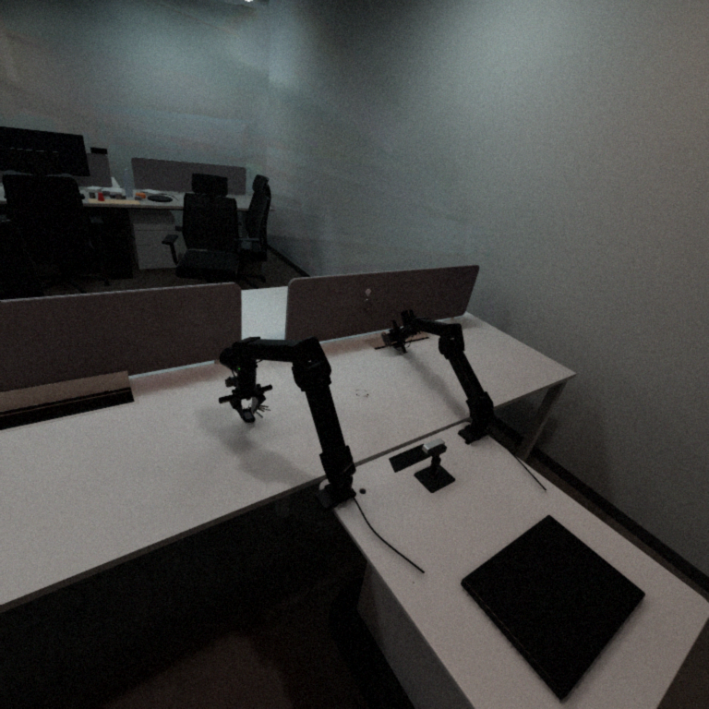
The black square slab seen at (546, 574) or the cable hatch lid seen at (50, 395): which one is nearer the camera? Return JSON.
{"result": "black square slab"}

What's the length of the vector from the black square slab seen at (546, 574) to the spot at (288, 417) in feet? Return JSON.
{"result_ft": 2.9}

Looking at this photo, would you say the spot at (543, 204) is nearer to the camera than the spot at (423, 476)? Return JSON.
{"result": false}

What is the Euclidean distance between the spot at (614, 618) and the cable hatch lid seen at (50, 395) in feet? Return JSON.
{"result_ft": 5.5}

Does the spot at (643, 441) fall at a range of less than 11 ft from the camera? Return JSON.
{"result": true}

